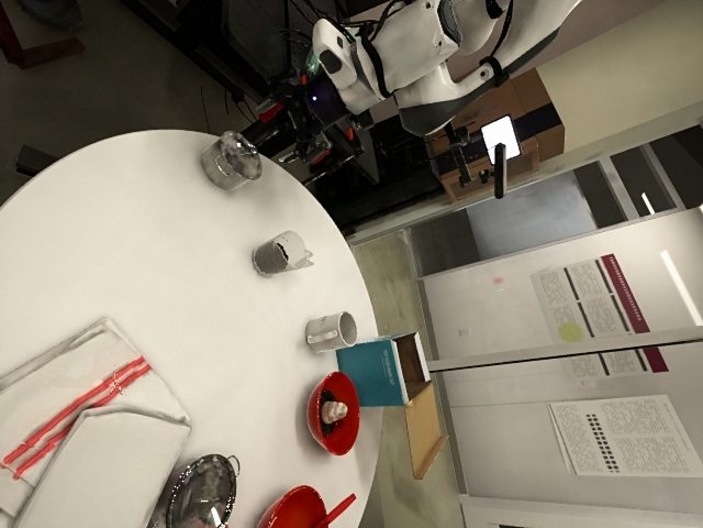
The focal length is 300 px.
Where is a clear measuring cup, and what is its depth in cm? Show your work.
Position in the image: (276, 261)
Edges: (257, 269), (305, 245)
Size in the image = √((305 − 257)² + (269 − 245)²) = 54 px
Physical size ≈ 11.2 cm
Depth = focal length × physical size / size in the image = 300 × 11.2 / 54 = 62.2 cm
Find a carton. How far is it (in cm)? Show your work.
Position in the image: (528, 90)
Edges: (526, 71), (555, 155)
Size in the image = √((555 − 526)² + (155 − 71)²) = 89 px
Physical size ≈ 53.4 cm
Depth = focal length × physical size / size in the image = 300 × 53.4 / 89 = 180.0 cm
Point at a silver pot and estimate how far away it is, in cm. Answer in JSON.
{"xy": [218, 173], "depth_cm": 57.3}
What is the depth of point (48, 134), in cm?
100.7
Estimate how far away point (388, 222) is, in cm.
243.6
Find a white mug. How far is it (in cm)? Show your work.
Position in the image: (337, 323)
Edges: (305, 336), (356, 327)
Size in the image = √((356 − 305)² + (336 − 327)²) = 52 px
Physical size ≈ 12.3 cm
Depth = focal length × physical size / size in the image = 300 × 12.3 / 52 = 71.0 cm
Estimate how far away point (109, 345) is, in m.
0.370
